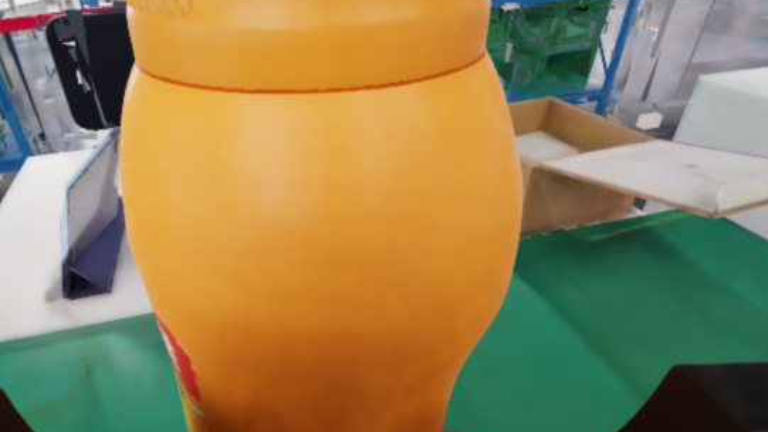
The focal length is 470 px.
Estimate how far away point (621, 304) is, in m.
0.543
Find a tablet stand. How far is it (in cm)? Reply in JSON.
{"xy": [91, 260], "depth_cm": 60.3}
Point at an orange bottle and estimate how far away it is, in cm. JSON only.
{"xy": [298, 13], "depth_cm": 5.3}
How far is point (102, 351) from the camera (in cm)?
50.3
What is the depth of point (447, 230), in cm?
6.2
